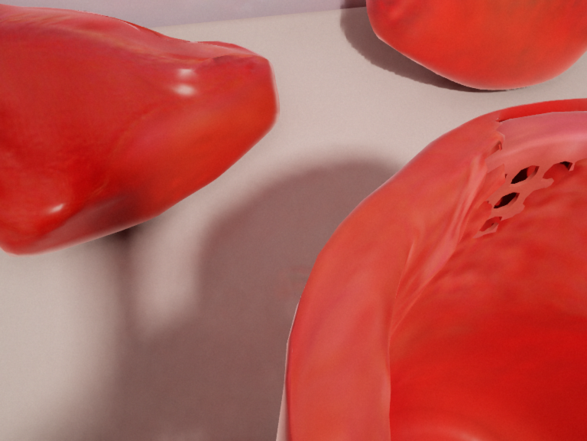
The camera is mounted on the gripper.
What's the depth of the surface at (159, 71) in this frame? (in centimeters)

48.9 cm

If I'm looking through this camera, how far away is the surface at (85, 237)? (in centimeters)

46.0 cm

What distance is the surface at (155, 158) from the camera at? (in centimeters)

46.7 cm

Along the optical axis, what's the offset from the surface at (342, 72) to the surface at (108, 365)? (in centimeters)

-16.9 cm

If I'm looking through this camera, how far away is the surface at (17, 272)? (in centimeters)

48.3 cm

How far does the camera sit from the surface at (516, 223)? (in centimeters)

27.8 cm

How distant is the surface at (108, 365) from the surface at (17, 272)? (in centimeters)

10.7 cm

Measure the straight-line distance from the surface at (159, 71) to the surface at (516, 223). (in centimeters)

32.0 cm

